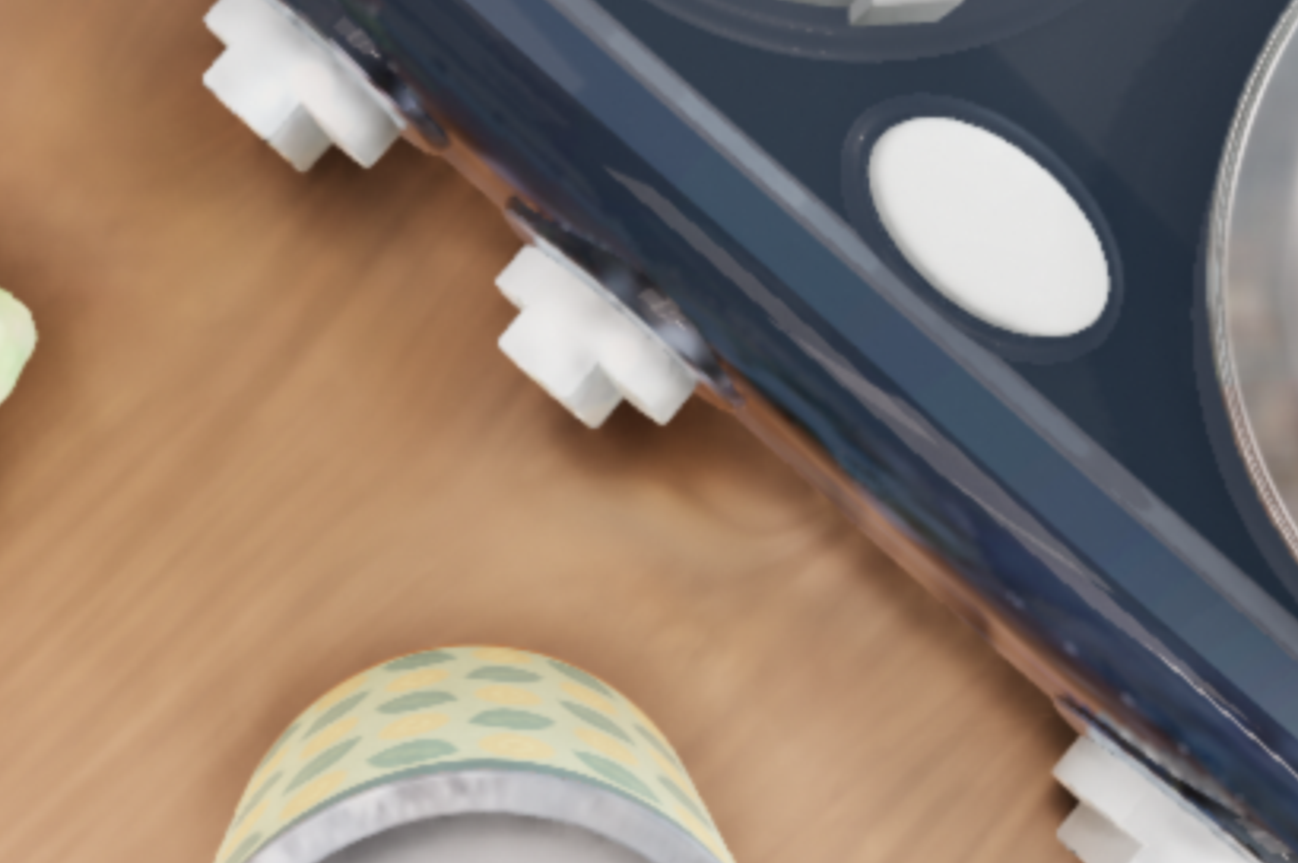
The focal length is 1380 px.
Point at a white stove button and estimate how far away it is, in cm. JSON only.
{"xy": [937, 217], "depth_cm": 14.4}
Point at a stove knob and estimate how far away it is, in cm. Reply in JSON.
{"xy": [563, 334], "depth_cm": 15.8}
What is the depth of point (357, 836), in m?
0.130
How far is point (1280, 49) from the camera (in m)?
0.134
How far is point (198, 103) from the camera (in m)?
0.188
